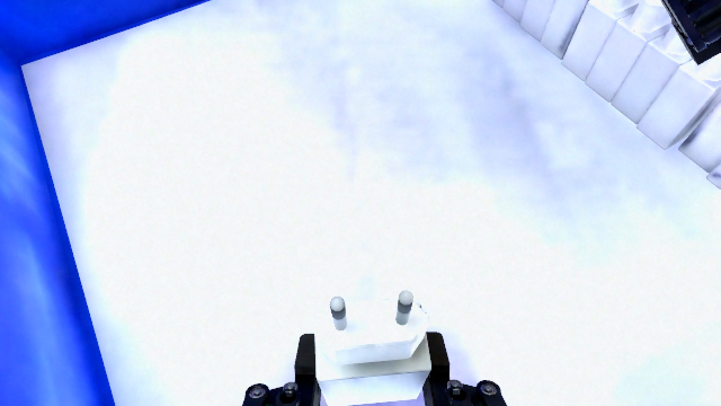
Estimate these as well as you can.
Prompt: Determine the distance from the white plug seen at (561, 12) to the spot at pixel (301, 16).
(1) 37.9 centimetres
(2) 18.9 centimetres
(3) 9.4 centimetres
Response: (2) 18.9 centimetres

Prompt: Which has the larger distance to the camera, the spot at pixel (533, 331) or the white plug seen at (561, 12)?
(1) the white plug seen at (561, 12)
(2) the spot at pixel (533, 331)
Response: (1) the white plug seen at (561, 12)

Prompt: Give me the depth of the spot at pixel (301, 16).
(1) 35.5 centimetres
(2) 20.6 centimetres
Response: (1) 35.5 centimetres

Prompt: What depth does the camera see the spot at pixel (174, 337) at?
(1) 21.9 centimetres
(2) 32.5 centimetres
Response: (1) 21.9 centimetres

